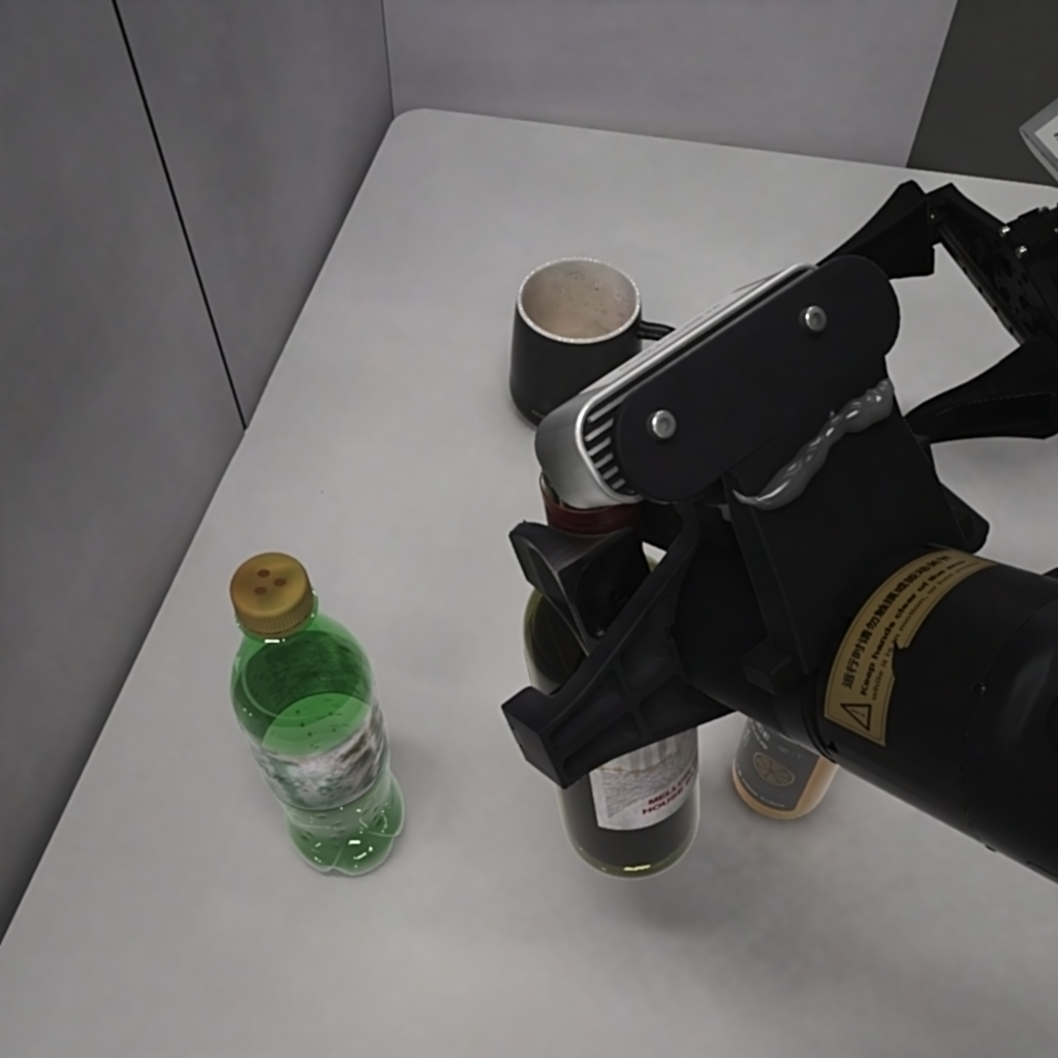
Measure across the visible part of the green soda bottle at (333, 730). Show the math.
Real size ≈ 6.0 cm
Opposite edges: (254, 757), (383, 714)
Size in the image = √((383 - 254)² + (757 - 714)²) = 136 px
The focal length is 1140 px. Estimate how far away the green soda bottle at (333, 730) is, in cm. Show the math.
Distance = focal length × real size / size in the image = 1140 × 6.0 / 136 = 50.3 cm
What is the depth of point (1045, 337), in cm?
51.6
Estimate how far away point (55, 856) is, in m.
0.622
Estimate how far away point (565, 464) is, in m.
0.234
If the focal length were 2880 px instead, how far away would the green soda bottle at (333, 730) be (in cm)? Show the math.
Distance = focal length × real size / size in the image = 2880 × 6.0 / 136 = 127.1 cm
